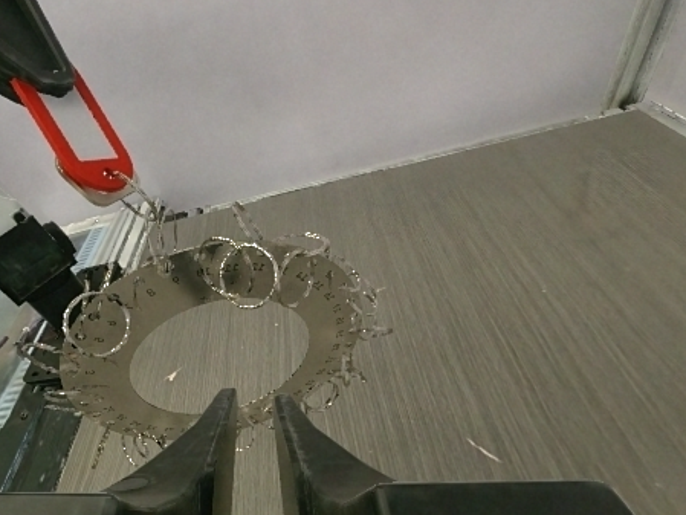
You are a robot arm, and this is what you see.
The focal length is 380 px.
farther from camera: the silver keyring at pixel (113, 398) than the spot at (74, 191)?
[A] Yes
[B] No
[B]
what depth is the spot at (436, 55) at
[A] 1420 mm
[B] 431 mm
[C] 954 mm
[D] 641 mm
[D]
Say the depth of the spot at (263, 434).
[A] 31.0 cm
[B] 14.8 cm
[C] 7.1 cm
[A]
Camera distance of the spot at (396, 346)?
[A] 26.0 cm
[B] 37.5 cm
[B]
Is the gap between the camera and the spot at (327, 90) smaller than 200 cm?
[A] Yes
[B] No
[A]
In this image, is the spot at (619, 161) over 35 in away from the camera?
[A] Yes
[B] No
[B]
